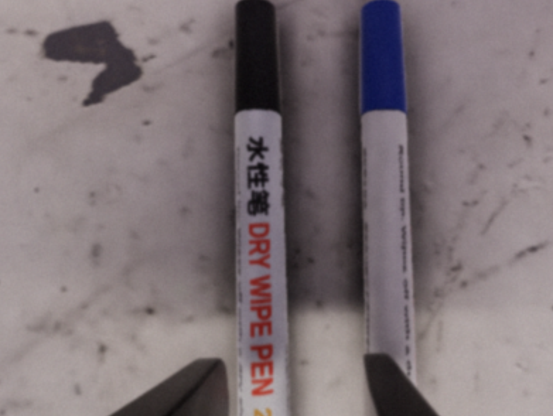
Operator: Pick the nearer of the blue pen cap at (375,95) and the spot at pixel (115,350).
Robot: The blue pen cap at (375,95).
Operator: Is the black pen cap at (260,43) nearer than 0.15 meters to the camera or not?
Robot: Yes.
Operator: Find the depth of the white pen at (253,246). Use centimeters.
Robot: 9.5 centimeters.
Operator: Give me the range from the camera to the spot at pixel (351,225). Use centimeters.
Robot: 10.5 centimeters.
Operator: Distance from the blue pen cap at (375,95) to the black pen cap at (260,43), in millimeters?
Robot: 36 millimeters.
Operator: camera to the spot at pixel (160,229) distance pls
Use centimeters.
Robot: 11.3 centimeters.
